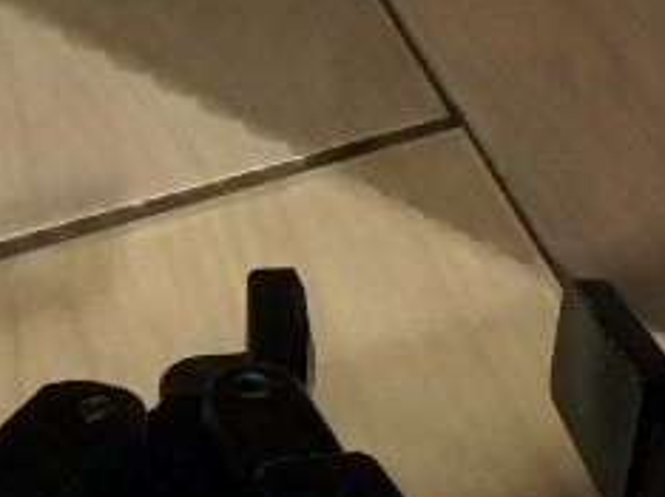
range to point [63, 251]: 268 millimetres
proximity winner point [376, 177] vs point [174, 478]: point [174, 478]
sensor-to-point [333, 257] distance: 276 millimetres
